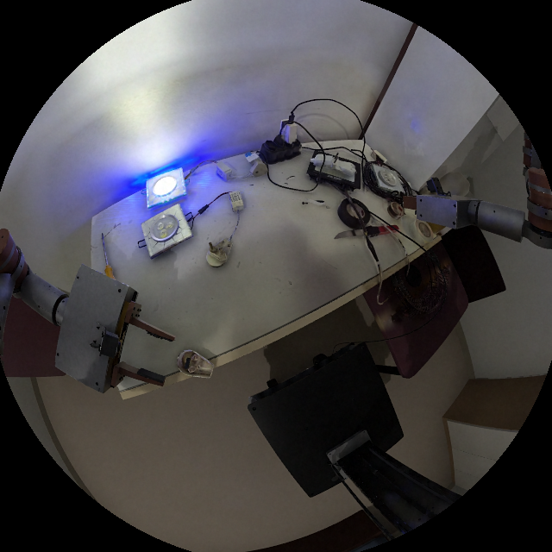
Q: Is the red handled knife at (x=377, y=230) nearer the camera than point (x=316, y=447), or is it the reverse?
A: red handled knife at (x=377, y=230)
Q: Is the unlit square spotlight at (x=172, y=232) nearer the camera than the coiled black cable at (x=378, y=160), or is it the reverse?
A: unlit square spotlight
Q: Is the white tape roll at (x=422, y=227) nearer the camera than the dark fan grille at (x=431, y=294), or is it the reverse?
A: white tape roll
